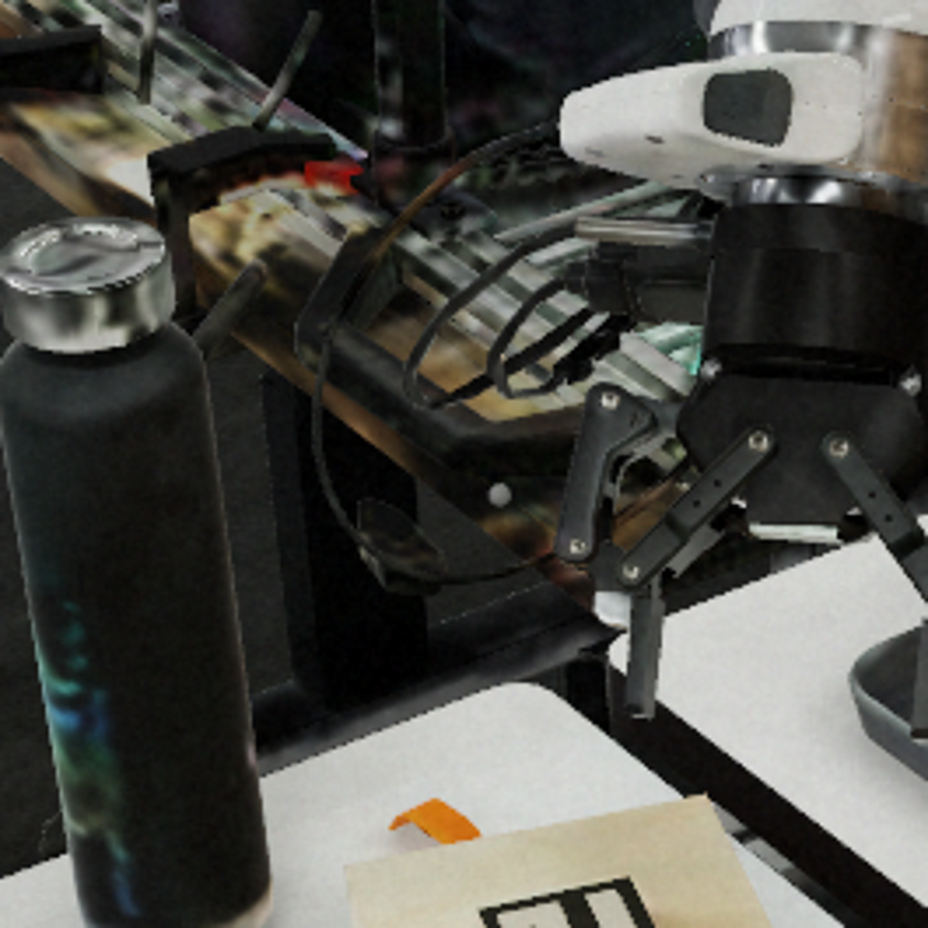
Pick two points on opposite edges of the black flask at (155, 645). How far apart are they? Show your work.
True size ~ 7.0 cm
Opposite edges: (38, 661), (241, 634)
Apparent size = sqrt((241 - 38)**2 + (661 - 634)**2) = 205 px
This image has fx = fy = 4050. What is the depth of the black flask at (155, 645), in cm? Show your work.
Distance = focal length * true size / apparent size = 4050 * 7.0 / 205 = 138.3 cm
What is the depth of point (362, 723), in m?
2.76
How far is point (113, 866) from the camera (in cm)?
142.8
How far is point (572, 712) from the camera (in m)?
1.58
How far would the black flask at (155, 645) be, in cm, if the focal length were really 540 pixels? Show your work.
Distance = focal length * true size / apparent size = 540 * 7.0 / 205 = 18.4 cm
